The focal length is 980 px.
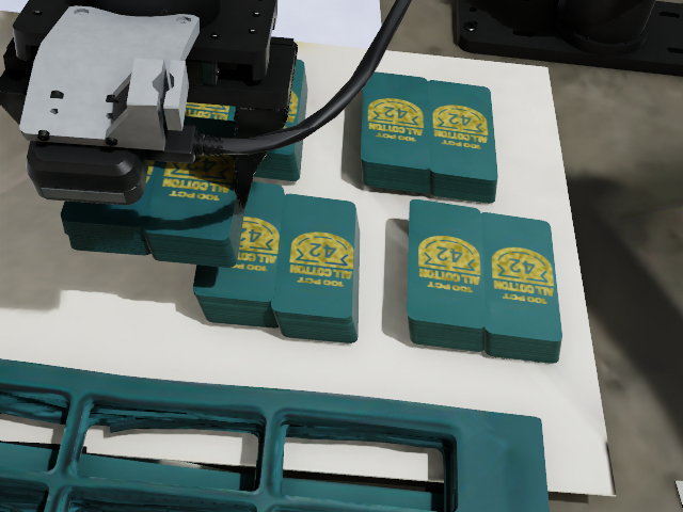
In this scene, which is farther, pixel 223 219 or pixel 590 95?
pixel 590 95

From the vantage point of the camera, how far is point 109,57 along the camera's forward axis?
36.4 cm

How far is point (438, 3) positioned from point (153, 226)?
35.7 centimetres

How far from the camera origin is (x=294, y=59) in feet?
1.414

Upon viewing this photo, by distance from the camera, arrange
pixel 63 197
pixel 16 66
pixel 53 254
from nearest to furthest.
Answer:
pixel 63 197 → pixel 16 66 → pixel 53 254

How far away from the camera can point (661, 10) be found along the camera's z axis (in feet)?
2.350

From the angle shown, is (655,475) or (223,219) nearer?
(223,219)

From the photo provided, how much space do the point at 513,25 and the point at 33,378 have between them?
1.378ft

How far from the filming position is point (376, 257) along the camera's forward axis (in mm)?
538

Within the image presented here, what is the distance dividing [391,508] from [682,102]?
0.393 meters

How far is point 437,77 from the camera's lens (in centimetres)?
63.3

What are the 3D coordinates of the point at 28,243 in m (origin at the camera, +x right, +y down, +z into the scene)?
(-0.166, -0.007, 0.521)

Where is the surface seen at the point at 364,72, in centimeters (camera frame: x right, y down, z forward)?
(0.9, -7.1, 38.0)

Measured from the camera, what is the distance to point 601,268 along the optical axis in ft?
1.893

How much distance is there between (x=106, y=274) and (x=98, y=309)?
22 mm

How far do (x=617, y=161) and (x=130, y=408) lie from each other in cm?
35.6

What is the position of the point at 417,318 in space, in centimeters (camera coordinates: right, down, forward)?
(3.8, 3.1, 48.3)

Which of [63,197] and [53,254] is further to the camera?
[53,254]

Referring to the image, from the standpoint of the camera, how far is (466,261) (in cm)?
50.9

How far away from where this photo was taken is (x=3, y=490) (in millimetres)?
417

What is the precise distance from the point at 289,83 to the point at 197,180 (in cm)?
7.8

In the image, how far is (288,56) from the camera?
0.431m

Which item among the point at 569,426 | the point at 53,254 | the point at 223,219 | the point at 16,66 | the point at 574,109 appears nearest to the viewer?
the point at 16,66
